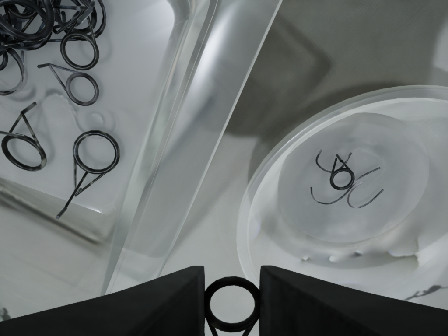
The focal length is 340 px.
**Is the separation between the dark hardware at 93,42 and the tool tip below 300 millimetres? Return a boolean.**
True

